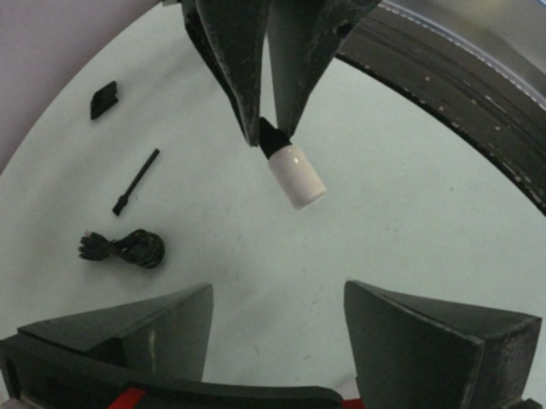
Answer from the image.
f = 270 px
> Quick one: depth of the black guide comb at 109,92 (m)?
0.311 m
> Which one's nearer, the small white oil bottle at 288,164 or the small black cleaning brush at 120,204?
the small white oil bottle
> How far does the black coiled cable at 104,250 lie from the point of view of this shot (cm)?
21.9 cm
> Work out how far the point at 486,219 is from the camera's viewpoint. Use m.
0.172 m
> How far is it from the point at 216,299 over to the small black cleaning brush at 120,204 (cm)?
14.1 cm
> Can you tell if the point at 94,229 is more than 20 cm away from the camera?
yes
